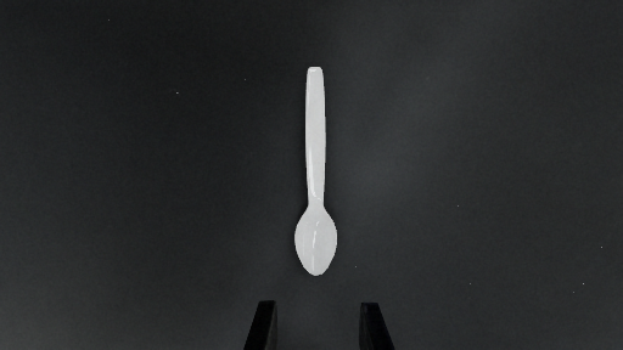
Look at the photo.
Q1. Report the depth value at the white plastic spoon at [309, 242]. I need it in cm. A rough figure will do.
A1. The depth is 16 cm.

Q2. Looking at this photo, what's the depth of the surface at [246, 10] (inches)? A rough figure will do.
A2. Around 5 in.

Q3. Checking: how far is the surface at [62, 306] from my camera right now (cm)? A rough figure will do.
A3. The depth is 19 cm.

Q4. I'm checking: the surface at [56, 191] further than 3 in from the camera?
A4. yes

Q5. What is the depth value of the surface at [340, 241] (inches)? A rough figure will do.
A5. Roughly 7 in from the viewpoint.

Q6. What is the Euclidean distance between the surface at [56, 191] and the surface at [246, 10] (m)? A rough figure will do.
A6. Somewhere around 0.19 m.

